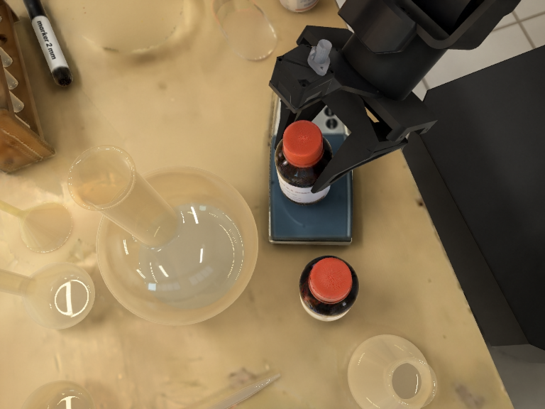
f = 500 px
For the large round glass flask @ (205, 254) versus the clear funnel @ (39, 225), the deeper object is the clear funnel.
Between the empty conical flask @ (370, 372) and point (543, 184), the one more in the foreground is the empty conical flask @ (370, 372).
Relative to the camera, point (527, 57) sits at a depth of 1.09 metres.
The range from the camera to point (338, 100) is 0.34 metres.
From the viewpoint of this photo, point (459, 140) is 1.05 metres away.
